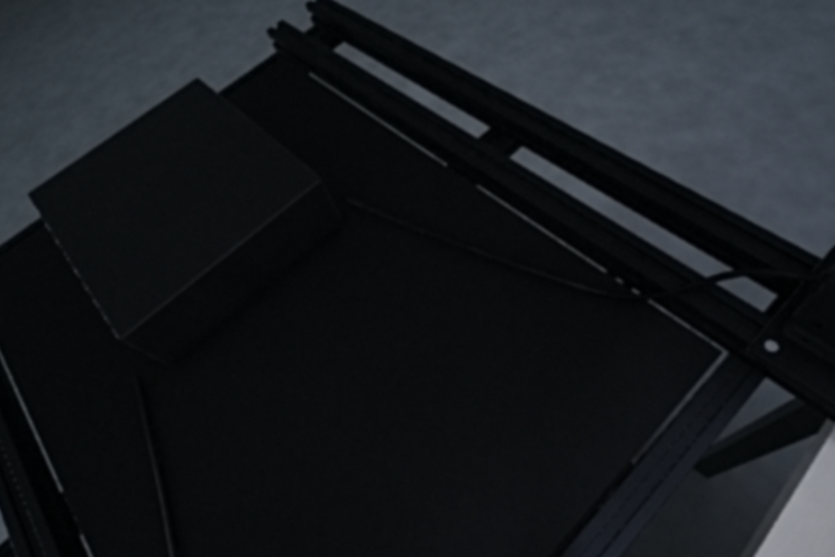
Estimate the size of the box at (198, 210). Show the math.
Actual size ≈ 23.0 cm
Edges: (85, 288), (287, 150)
Size in the image = √((287 - 85)² + (288 - 150)²) = 245 px
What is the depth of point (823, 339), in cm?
34.2
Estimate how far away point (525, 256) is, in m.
0.468
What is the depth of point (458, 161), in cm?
53.4
